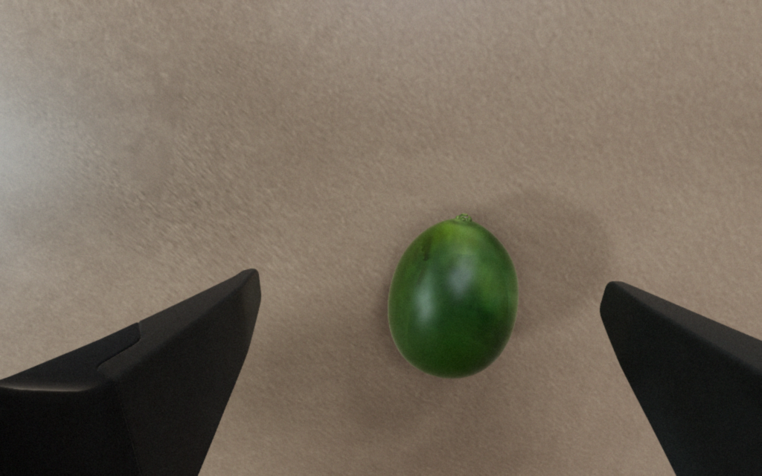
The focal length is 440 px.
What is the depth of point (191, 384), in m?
0.076
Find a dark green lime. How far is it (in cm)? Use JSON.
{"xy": [450, 288], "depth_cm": 18.0}
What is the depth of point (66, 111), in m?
0.209
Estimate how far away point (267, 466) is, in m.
0.294
